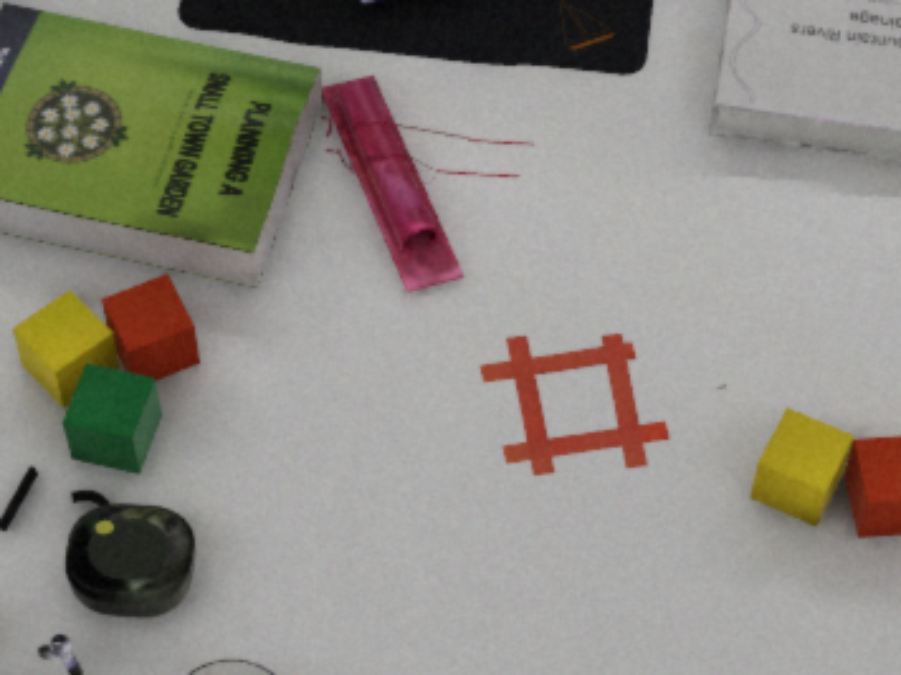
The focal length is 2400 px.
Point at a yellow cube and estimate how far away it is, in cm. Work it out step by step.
Pixel: (818, 466)
Edge pixels: (782, 510), (820, 422)
Span in pixels = sqrt((820 - 782)**2 + (510 - 422)**2) = 96 px
Real span ~ 6.6 cm
Distance from the camera = focal length * real span / span in pixels = 2400 * 6.6 / 96 = 165.0 cm
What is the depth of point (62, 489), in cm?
164.1
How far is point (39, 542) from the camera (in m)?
1.62
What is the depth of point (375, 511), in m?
1.63
